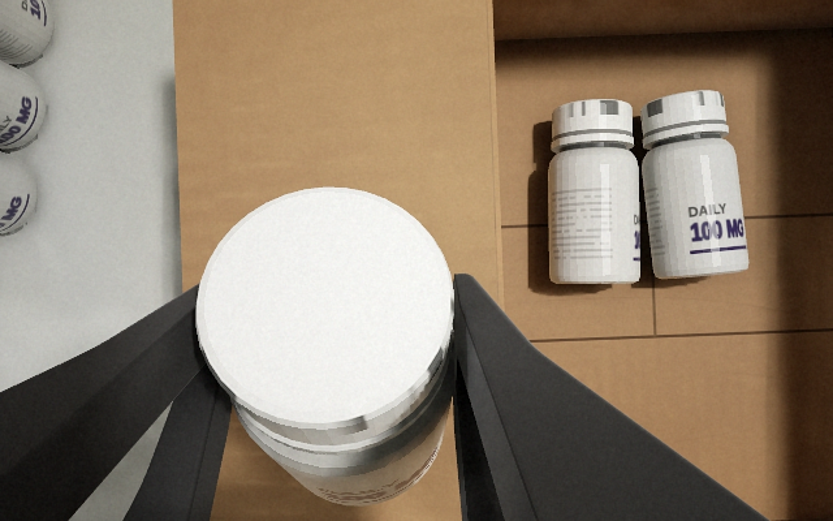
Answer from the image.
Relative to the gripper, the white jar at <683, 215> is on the right.
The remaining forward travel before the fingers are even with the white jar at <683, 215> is 149mm.
